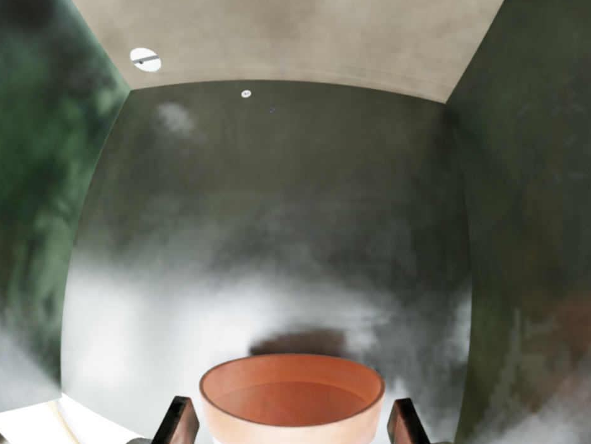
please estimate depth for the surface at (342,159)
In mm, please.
Approximately 166 mm.
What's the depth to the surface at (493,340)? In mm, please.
Looks like 104 mm.
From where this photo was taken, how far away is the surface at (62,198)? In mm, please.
Maybe 142 mm.
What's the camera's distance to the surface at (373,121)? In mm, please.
The depth is 175 mm.
